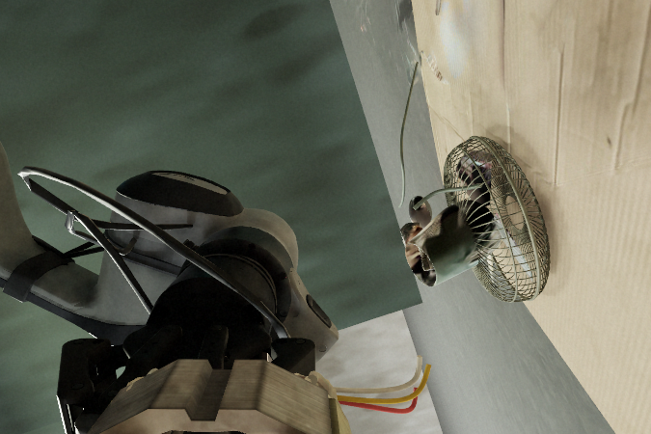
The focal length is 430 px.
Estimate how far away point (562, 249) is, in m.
0.477
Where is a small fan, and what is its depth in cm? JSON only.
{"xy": [460, 250], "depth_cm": 53.2}
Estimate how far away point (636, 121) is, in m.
0.301
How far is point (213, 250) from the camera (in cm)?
31.8
